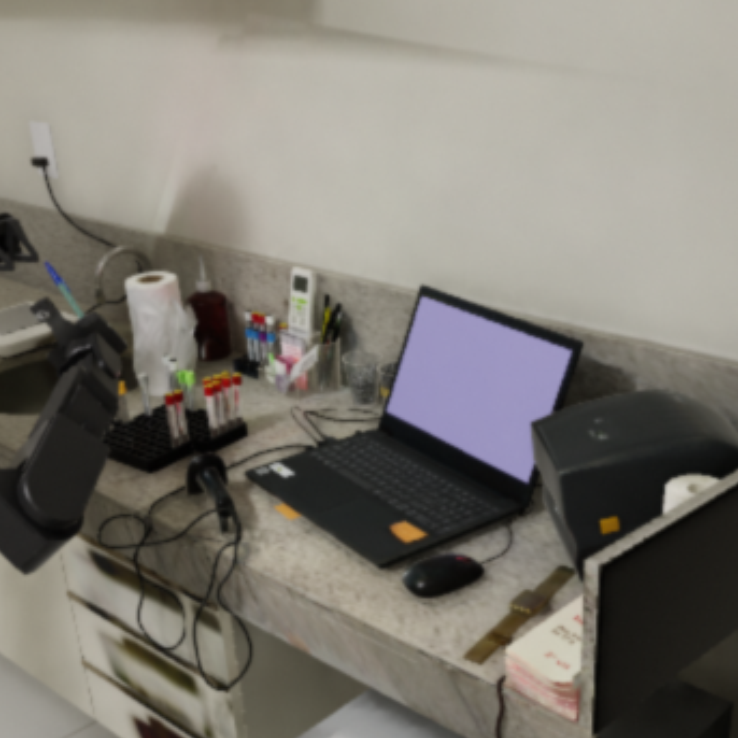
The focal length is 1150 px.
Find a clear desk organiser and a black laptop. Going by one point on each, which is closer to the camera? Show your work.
Clear desk organiser: at (323, 371), depth ≈ 202.2 cm
Black laptop: at (399, 502), depth ≈ 162.8 cm
Depths: 162.8 < 202.2
Answer: black laptop
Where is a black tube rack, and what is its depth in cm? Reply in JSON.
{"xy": [143, 446], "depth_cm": 182.6}
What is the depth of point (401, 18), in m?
1.702
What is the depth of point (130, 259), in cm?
239.7
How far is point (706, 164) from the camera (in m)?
1.458
